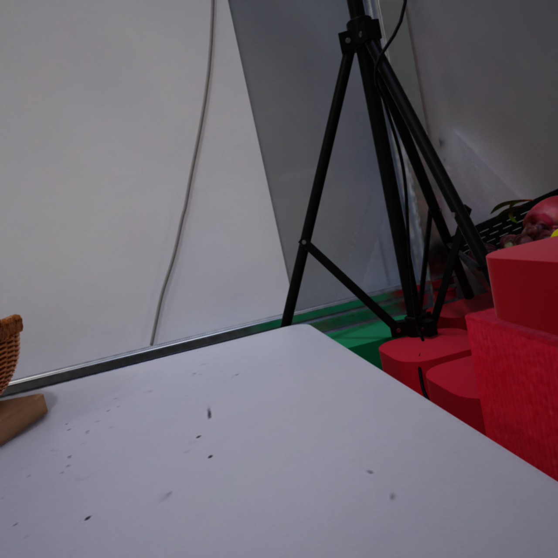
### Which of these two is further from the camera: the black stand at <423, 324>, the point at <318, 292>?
point at <318, 292>

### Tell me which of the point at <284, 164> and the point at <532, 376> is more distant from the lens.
point at <284, 164>

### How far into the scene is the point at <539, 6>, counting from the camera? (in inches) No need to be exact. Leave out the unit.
38

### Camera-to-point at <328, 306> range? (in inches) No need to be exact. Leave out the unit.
35

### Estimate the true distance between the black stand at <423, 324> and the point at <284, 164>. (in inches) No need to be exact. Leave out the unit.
16

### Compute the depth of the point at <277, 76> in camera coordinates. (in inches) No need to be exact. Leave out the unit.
36

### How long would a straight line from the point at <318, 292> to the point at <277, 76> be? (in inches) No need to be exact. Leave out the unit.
17

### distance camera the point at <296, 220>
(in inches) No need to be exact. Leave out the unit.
37

